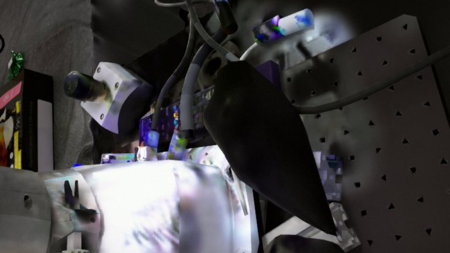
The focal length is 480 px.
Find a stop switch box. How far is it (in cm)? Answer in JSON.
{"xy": [107, 106], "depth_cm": 64.6}
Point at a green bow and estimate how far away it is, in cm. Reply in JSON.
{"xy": [14, 68], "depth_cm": 98.5}
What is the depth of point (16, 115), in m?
0.825
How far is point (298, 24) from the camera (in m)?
0.510
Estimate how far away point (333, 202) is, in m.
0.422
